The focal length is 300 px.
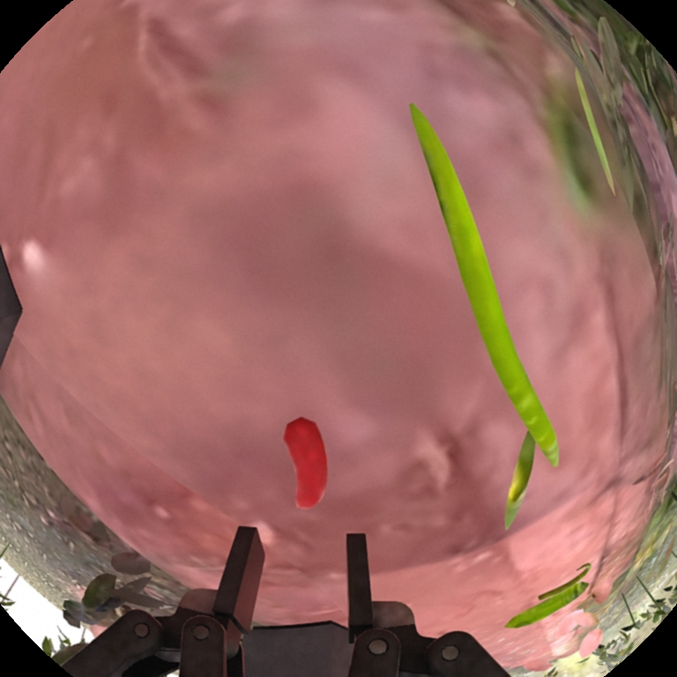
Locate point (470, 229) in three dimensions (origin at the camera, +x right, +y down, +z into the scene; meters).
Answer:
(0.050, -0.041, 0.099)

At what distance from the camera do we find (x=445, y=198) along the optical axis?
98 mm

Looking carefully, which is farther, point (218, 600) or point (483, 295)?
point (483, 295)

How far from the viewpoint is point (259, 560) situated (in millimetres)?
88

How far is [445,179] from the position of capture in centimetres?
9.5

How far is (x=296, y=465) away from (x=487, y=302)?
10.9cm

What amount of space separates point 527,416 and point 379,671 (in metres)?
0.124

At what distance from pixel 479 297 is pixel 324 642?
1.139 ft

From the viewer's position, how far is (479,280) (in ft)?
0.342

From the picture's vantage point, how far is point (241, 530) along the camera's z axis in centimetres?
8.8

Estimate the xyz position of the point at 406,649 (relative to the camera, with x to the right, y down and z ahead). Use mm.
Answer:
(18, 84, 46)

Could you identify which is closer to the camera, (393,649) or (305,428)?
(393,649)

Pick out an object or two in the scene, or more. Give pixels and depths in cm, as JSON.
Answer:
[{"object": "small red pepper", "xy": [301, 437], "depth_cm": 12.4}]

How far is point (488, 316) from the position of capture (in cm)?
10.8

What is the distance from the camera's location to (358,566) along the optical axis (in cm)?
7.5

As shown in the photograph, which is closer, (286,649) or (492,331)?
(492,331)

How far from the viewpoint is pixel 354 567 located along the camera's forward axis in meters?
0.074

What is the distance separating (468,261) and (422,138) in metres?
0.051
